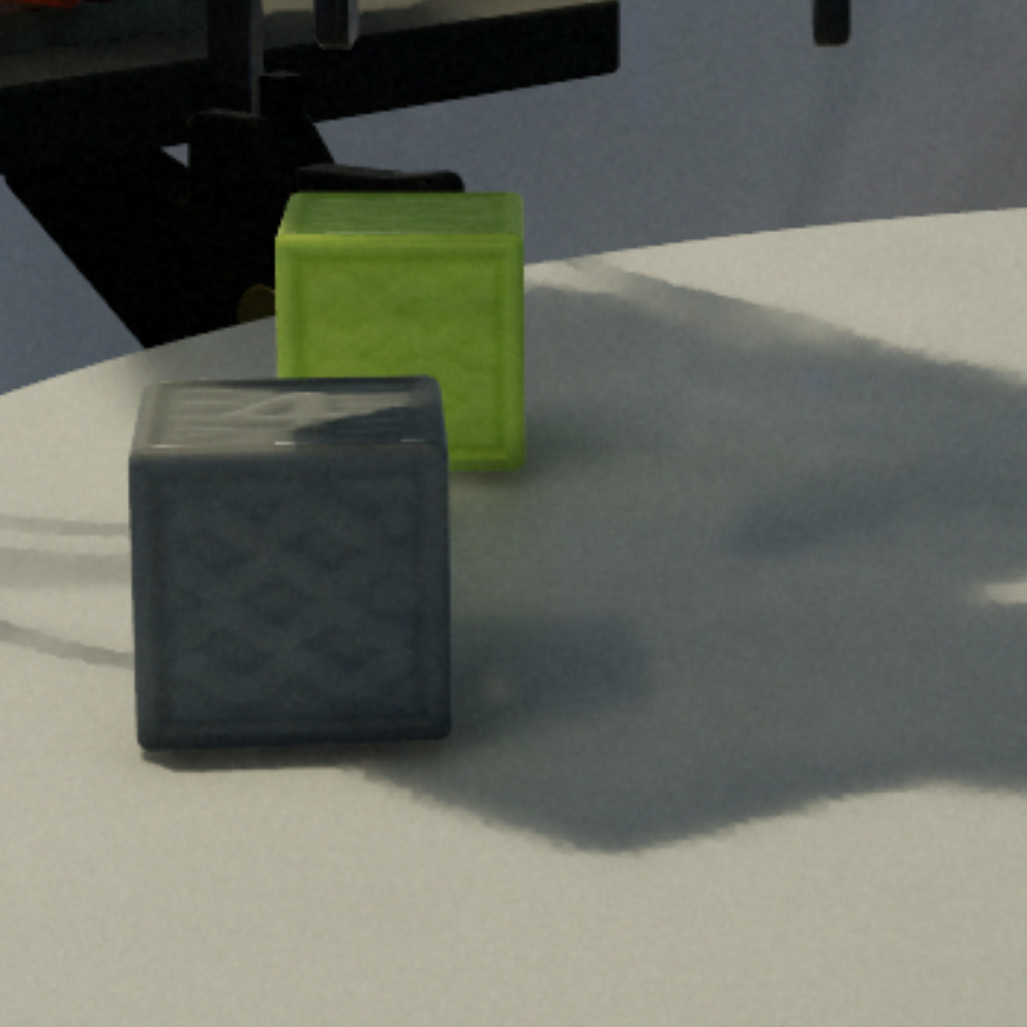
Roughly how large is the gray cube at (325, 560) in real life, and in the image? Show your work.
Real size ≈ 5.4 cm
Opposite edges: (131, 567), (450, 557)
Size in pixels = √((450 - 131)² + (567 - 557)²) = 319 px
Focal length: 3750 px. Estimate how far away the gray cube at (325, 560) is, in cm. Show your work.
Depth = focal length × real size / size in pixels = 3750 × 5.4 / 319 = 63.5 cm
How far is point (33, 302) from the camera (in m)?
2.487
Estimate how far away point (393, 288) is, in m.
0.822
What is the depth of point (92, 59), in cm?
110.5
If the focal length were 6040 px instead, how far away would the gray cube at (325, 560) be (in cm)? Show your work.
Depth = focal length × real size / size in pixels = 6040 × 5.4 / 319 = 102.2 cm
